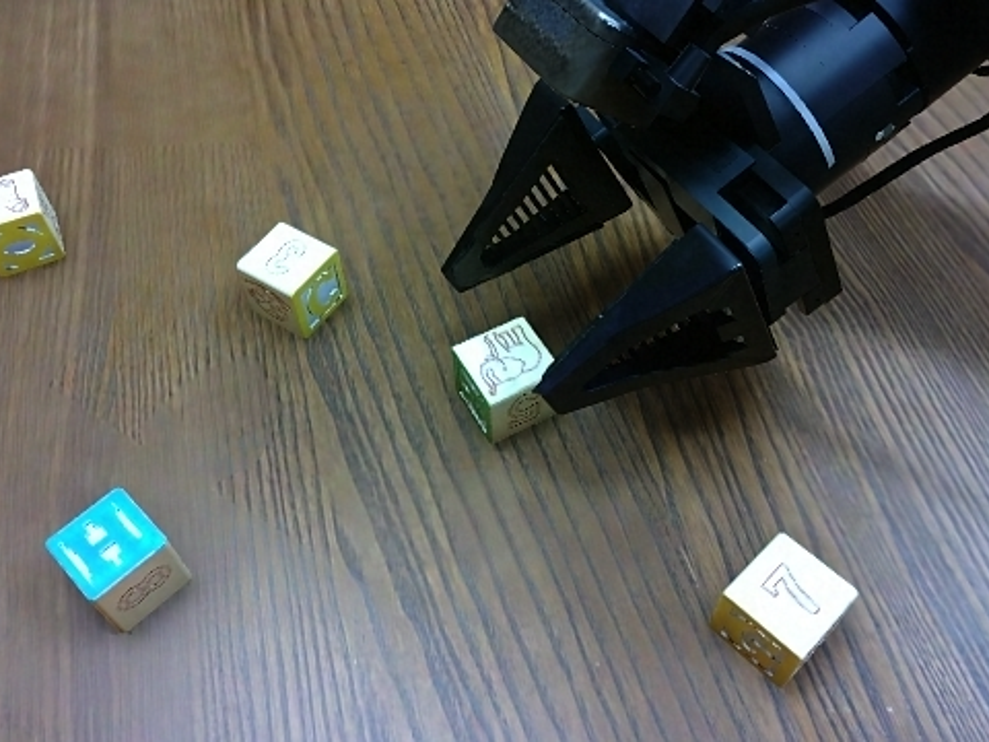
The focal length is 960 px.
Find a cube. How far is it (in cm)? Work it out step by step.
Position in the image: (491, 394)
Endpoints: (484, 334), (530, 426)
Span in the image = √((530 − 484)² + (426 − 334)²) = 103 px
Physical span ≈ 4.0 cm
Distance = focal length × physical span ÷ span in the image = 960 × 4.0 ÷ 103 = 37.3 cm
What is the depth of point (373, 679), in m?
0.316
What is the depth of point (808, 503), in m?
0.344
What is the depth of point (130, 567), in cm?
31.1
